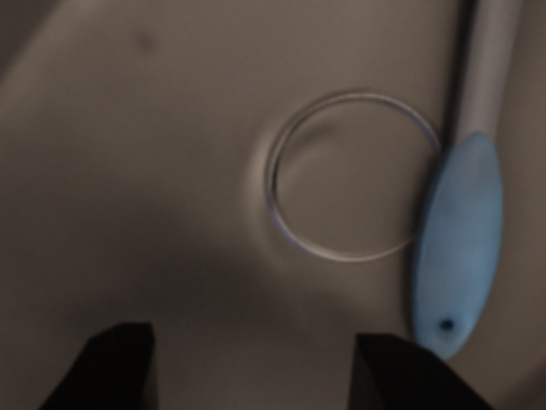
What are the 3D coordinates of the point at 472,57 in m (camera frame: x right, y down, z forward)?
(0.039, -0.029, 0.126)

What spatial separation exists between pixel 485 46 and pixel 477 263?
0.046 meters

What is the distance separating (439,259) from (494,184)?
0.019 meters

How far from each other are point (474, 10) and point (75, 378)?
9.8 cm

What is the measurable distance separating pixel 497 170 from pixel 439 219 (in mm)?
16

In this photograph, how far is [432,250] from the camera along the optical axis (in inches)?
5.42

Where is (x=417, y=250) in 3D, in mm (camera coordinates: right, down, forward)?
(31, 10, 140)

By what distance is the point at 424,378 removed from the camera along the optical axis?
4.04 inches

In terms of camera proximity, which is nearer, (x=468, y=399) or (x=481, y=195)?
(x=468, y=399)

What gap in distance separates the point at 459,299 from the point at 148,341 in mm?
71

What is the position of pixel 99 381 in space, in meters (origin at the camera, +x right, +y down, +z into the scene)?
(-0.027, 0.027, 0.096)

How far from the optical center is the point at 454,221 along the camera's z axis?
135 mm

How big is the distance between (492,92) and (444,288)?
0.140ft

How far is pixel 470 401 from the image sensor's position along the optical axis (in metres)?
0.097

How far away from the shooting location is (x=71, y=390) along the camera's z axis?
9.4 centimetres

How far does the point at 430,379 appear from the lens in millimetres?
102

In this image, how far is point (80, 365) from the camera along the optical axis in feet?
0.329

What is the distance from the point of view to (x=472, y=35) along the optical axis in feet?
0.408

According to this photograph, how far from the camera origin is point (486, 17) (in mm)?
123
